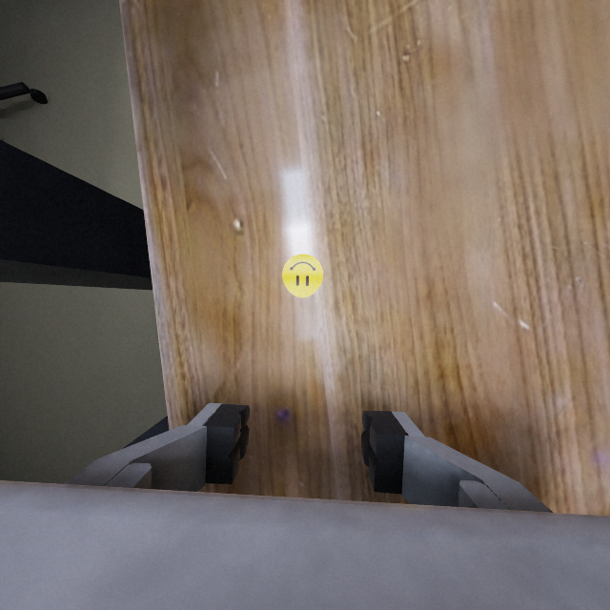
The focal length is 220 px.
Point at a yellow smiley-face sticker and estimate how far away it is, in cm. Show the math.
Position in the image: (308, 279)
Edge pixels: (302, 254), (302, 297)
Size in pixels = 297 - 254 = 43 px
Actual size: about 2.6 cm
Depth = focal length * actual size / size in pixels = 220 * 2.6 / 43 = 13.3 cm
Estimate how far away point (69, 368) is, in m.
1.146
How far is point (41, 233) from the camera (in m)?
0.275
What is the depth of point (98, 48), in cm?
108.6
